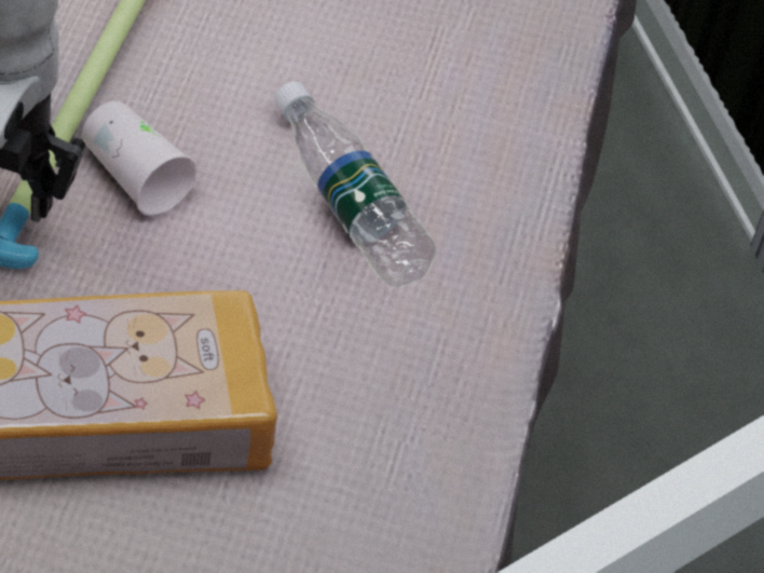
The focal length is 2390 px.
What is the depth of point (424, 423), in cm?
203.4
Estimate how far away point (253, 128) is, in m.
2.258
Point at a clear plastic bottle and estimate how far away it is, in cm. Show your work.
Position in the image: (373, 228)
Edges: (330, 208), (383, 171)
Apparent span = sqrt((383 - 330)**2 + (208 - 171)**2) = 65 px
True span ~ 5.8 cm
Depth = focal length * true span / apparent span = 2390 * 5.8 / 65 = 213.3 cm
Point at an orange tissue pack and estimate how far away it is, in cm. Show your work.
Position in the image: (83, 404)
Edges: (100, 295), (108, 474)
Apparent span = sqrt((108 - 100)**2 + (474 - 295)**2) = 179 px
True span ~ 14.9 cm
Depth = focal length * true span / apparent span = 2390 * 14.9 / 179 = 198.9 cm
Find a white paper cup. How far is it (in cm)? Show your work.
Position in the image: (159, 173)
Edges: (92, 111), (181, 200)
Apparent span = sqrt((181 - 92)**2 + (200 - 111)**2) = 126 px
True span ~ 11.5 cm
Depth = focal length * true span / apparent span = 2390 * 11.5 / 126 = 218.1 cm
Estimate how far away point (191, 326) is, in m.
2.003
